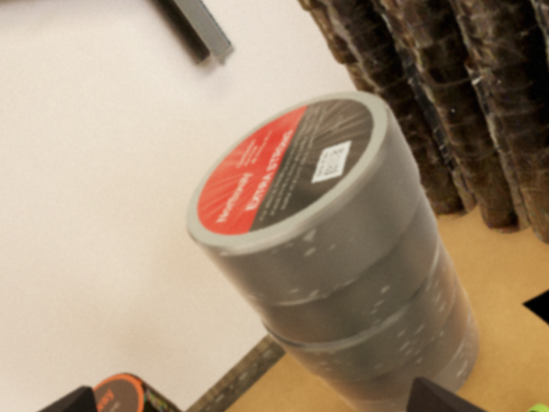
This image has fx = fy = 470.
Width across the grey duct tape roll at (295, 165), please. Measure in cm.
13.1 centimetres, roughly.

